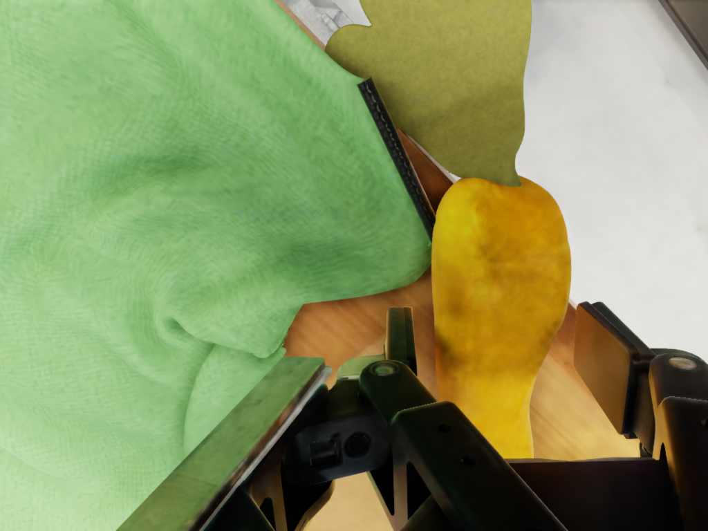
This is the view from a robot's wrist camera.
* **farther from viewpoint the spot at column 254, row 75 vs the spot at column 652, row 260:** the spot at column 652, row 260
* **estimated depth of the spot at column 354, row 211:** 0.16 meters
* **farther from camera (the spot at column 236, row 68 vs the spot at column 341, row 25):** the spot at column 341, row 25
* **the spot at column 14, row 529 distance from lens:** 0.22 meters
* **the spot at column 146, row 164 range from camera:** 0.16 meters
